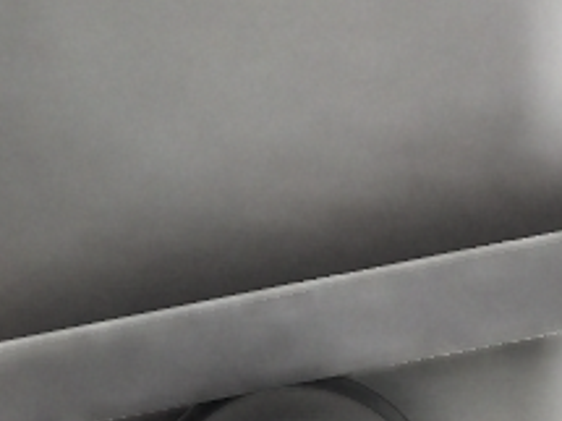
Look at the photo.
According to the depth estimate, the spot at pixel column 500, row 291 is 127 mm from the camera.
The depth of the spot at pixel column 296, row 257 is 157 mm.
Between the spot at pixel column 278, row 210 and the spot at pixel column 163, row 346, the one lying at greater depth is the spot at pixel column 278, row 210.
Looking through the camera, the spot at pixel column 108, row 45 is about 155 mm away.
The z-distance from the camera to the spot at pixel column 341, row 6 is 157 mm.
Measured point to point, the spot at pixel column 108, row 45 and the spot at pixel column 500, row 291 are 71 mm apart.
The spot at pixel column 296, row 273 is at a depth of 157 mm.
